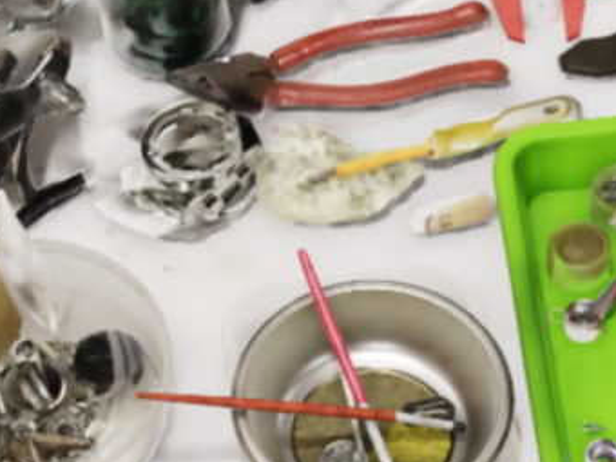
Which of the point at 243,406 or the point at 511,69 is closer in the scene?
the point at 243,406

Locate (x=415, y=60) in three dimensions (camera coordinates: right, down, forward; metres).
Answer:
(0.060, -0.094, 1.787)

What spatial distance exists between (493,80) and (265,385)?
23.6 centimetres

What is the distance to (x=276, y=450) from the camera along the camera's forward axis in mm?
1635

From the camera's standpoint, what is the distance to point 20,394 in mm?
1644

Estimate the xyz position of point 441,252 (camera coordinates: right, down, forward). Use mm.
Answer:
(71, 12, 1713)

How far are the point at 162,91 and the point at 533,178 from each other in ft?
0.708

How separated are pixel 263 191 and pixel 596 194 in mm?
178

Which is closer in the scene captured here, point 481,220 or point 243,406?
point 243,406

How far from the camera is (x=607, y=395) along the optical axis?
1652 mm

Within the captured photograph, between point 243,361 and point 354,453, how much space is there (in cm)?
7.3

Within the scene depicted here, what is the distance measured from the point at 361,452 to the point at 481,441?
6.1 centimetres

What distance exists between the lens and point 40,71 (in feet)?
5.466

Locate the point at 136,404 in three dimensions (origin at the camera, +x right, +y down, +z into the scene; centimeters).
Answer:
(-8.8, 8.9, 165.2)

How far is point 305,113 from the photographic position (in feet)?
5.800

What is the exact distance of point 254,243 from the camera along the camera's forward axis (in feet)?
5.640

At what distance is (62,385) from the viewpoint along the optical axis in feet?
5.404

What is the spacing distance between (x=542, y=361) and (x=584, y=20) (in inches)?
10.23

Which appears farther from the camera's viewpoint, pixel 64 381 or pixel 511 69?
pixel 511 69

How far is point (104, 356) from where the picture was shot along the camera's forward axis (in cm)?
165.5

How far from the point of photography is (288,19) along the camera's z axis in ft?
5.924
